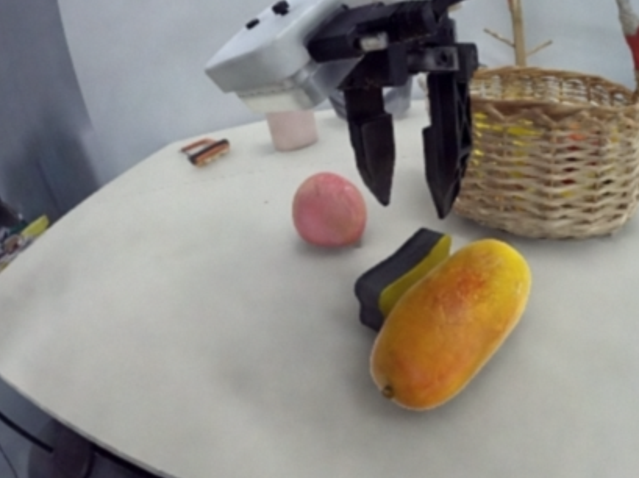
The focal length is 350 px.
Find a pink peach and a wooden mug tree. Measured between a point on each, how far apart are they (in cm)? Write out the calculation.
Pink peach: at (322, 200), depth ~ 24.8 cm
Wooden mug tree: at (521, 39), depth ~ 51.3 cm
Difference across the image ~ 51.3 cm
Depth difference = 51.3 - 24.8 = 26.5 cm
Distance = sqrt(difference across the image**2 + depth difference**2) = sqrt(51.3**2 + 26.5**2) = 57.7 cm
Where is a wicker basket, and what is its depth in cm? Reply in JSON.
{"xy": [610, 219], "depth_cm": 21.4}
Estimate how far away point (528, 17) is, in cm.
54.7
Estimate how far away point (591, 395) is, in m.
0.135
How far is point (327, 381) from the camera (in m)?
0.176
